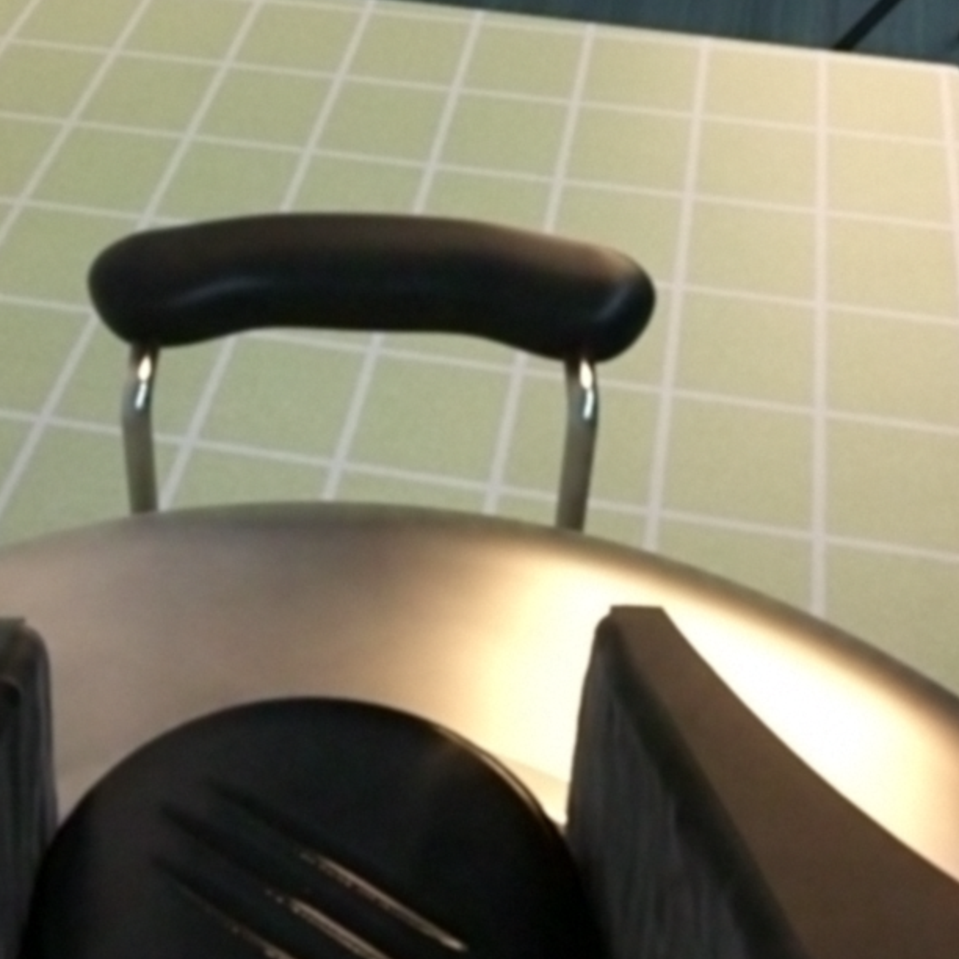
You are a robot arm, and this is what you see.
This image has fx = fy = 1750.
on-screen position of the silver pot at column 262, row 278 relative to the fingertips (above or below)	Above.
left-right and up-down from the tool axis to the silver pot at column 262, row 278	Left 5 mm, down 15 mm.
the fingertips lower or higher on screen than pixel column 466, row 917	Higher.
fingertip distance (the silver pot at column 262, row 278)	130 mm.
